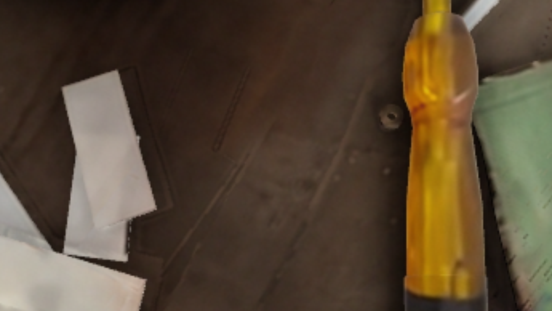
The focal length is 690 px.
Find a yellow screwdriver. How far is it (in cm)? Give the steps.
Position in the image: (434, 282)
Opposite edges: (409, 171), (476, 171)
Size in the image = 476 − 409 = 67 px
Physical size ≈ 1.5 cm
Distance = focal length × physical size / size in the image = 690 × 1.5 / 67 = 15.4 cm
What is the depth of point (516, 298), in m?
0.16
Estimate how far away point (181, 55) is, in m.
0.17
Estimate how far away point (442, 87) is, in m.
0.15
